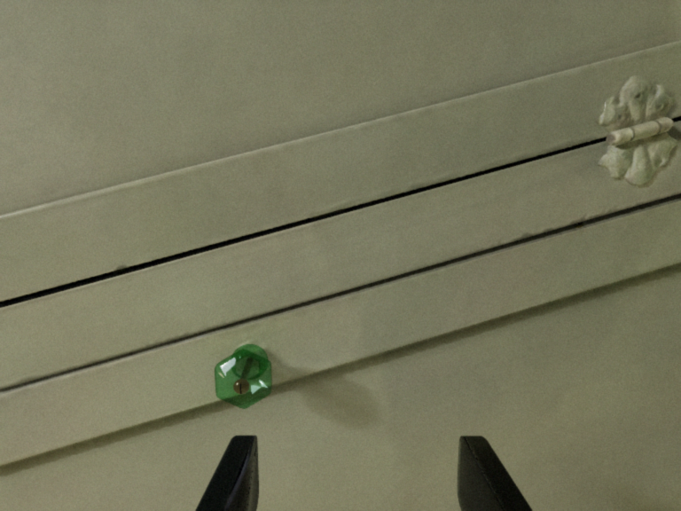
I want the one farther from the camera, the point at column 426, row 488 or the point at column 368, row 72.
the point at column 426, row 488

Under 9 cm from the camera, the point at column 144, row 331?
nope

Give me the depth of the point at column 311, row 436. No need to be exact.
22 cm

